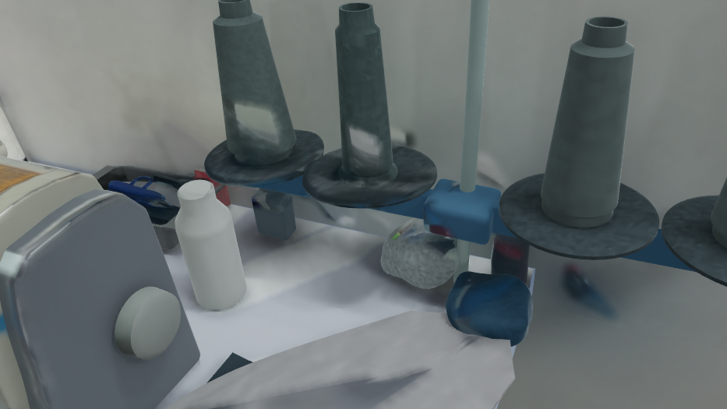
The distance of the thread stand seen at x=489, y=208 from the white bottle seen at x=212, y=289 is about 31.2 centimetres.
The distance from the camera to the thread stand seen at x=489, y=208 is 57.0 centimetres.
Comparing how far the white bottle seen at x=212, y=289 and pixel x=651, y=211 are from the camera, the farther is the white bottle seen at x=212, y=289.
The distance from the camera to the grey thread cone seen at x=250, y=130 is 63.0 centimetres.
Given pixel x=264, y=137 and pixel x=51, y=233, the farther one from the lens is pixel x=264, y=137.
